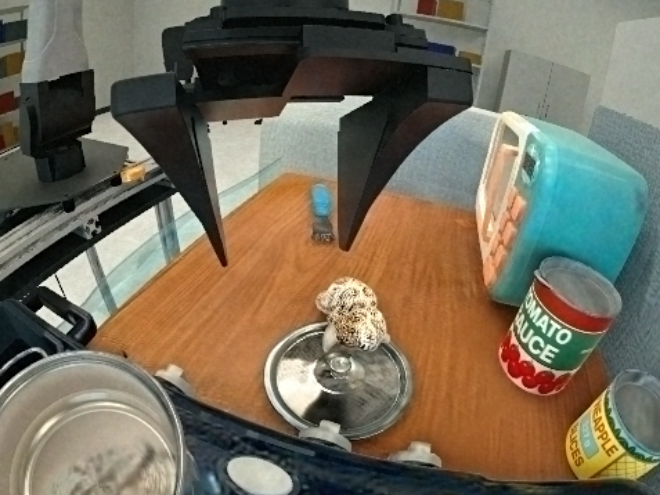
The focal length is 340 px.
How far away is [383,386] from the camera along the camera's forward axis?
20.7cm

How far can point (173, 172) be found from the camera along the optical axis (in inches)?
4.69

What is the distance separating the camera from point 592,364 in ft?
0.715

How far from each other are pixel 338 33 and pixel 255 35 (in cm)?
2.5

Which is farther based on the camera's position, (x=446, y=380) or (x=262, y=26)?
(x=446, y=380)

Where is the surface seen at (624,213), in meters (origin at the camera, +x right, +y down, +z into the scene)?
(0.213, -0.025, 0.181)

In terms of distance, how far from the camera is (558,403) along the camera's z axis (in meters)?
0.191

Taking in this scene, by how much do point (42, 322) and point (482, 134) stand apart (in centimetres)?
60.9

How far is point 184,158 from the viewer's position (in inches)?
4.48

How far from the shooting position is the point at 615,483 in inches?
3.90

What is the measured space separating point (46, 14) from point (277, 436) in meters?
0.374

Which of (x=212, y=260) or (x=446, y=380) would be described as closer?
(x=446, y=380)

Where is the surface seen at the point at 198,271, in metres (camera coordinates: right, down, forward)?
(-0.121, 0.022, 0.297)

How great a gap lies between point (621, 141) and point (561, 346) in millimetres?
250

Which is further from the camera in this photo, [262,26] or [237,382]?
[237,382]

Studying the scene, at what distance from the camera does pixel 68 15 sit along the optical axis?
0.198 m

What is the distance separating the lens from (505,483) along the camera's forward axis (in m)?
0.114

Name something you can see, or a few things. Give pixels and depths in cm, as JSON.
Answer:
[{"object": "white stove button", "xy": [270, 474], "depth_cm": 11.8}, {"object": "tomato sauce can", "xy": [552, 339], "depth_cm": 17.7}, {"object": "stove knob", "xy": [424, 455], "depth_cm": 14.0}, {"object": "fork", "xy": [325, 227], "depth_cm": 37.2}, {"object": "silver pot", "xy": [83, 451], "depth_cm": 10.2}]
